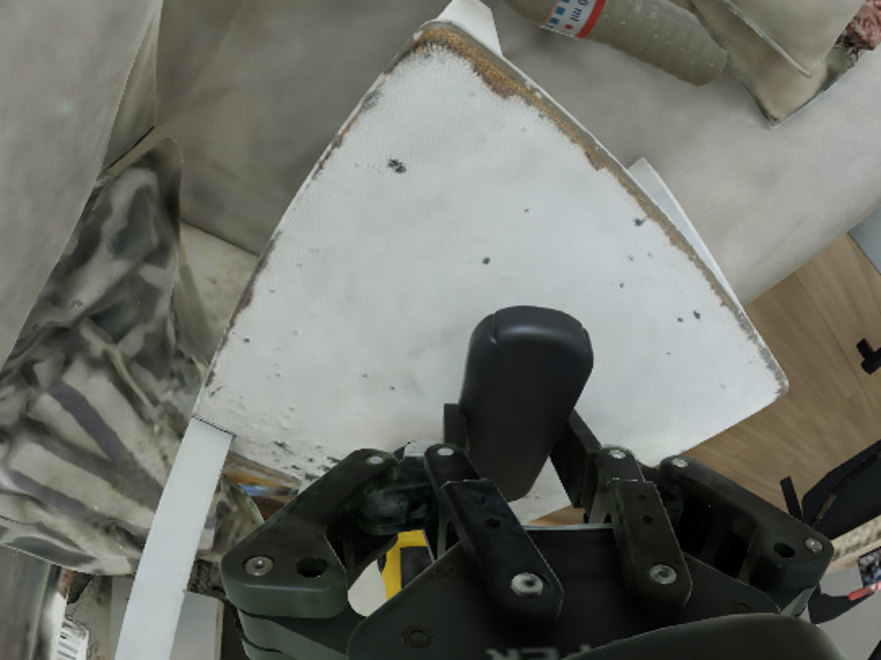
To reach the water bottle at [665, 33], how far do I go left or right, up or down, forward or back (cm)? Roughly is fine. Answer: 15 centimeters right; 24 centimeters up; 16 centimeters forward
